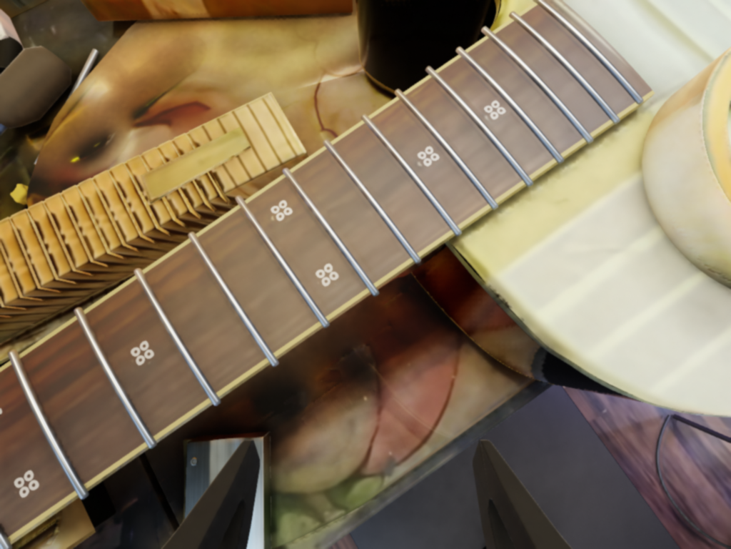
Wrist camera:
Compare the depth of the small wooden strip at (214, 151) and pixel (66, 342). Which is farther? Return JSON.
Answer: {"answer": "small wooden strip at (214, 151)"}
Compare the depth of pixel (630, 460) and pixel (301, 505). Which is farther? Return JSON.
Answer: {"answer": "pixel (630, 460)"}
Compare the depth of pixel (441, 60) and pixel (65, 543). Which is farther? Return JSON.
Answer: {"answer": "pixel (441, 60)"}
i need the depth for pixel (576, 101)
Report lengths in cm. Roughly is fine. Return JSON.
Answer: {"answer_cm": 13}
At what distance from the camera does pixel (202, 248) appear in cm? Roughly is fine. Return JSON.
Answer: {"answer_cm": 12}
